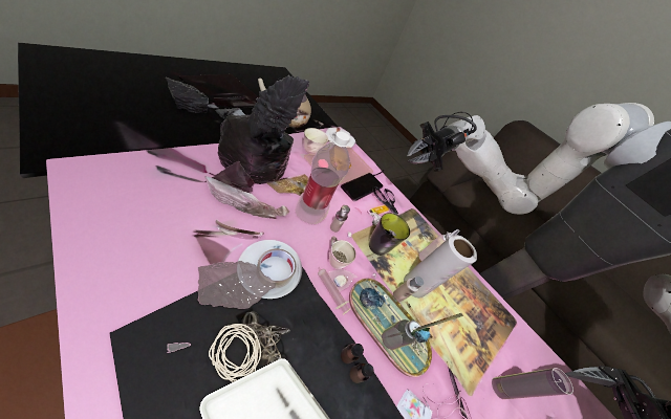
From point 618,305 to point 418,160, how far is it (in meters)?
1.766

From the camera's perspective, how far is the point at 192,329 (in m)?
0.449

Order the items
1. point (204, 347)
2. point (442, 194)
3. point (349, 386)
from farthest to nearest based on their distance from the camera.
1. point (442, 194)
2. point (349, 386)
3. point (204, 347)

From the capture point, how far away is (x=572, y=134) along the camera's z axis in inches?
25.16

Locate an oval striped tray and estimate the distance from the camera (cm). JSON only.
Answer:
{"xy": [364, 314], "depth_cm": 56.8}

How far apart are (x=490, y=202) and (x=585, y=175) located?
60.7cm

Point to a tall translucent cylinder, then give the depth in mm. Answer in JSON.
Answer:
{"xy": [505, 388], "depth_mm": 536}

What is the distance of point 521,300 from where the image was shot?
60.89 inches

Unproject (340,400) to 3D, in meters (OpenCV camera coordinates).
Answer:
(0.009, 0.358, 0.453)

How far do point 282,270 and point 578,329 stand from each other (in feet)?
5.670

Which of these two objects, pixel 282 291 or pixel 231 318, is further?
pixel 282 291

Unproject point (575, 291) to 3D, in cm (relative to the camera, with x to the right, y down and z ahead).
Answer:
(137.2, 47.1, 138.5)

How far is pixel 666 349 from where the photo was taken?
1323mm

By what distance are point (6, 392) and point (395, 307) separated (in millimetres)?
858

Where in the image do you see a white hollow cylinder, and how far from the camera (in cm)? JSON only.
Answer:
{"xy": [458, 258], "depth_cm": 51.3}

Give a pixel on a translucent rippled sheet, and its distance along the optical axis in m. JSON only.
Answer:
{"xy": [219, 284], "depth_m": 0.481}

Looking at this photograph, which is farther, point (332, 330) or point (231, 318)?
point (332, 330)

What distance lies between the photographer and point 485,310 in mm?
702

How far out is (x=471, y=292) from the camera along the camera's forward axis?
2.384 ft

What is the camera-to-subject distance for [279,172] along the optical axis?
721 millimetres

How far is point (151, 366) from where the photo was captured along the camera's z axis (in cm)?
40.0
